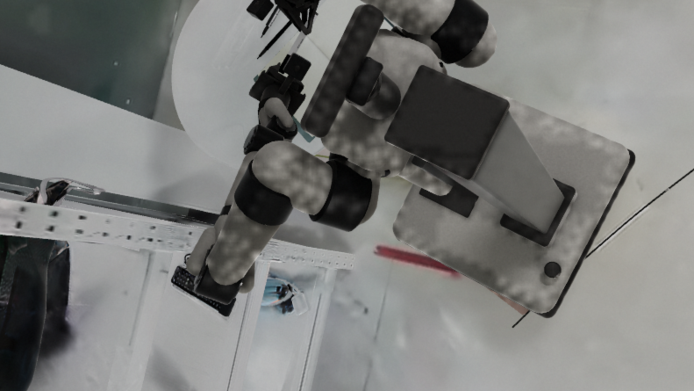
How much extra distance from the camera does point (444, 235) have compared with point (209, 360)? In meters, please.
0.27 metres.
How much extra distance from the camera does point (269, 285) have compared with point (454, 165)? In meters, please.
1.14 metres.
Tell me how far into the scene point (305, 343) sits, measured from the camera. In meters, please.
2.08 metres.
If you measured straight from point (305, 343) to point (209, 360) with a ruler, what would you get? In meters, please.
0.44 metres.
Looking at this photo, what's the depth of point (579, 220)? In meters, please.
1.85 metres.
